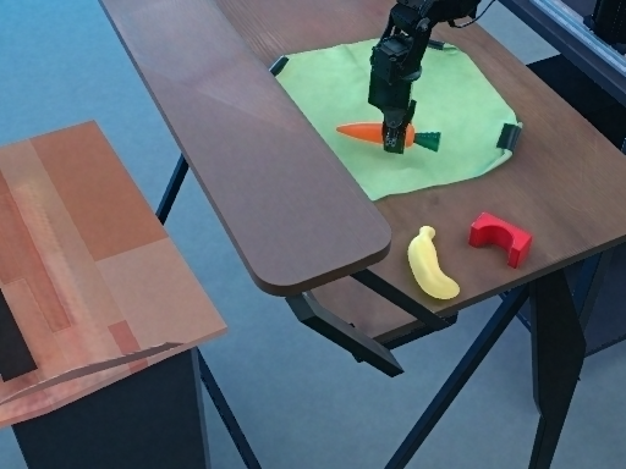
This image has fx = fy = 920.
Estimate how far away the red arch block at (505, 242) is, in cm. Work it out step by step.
Physical size: about 6.8 cm
Opposite edges: (471, 226), (528, 254)
Size in pixels = sqrt((528 - 471)^2 + (254 - 226)^2) = 64 px
Distance from the camera = focal length * physical size / size in pixels = 920 * 6.8 / 64 = 97.8 cm
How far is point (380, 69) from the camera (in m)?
0.98
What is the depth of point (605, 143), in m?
1.13
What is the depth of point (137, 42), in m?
1.04
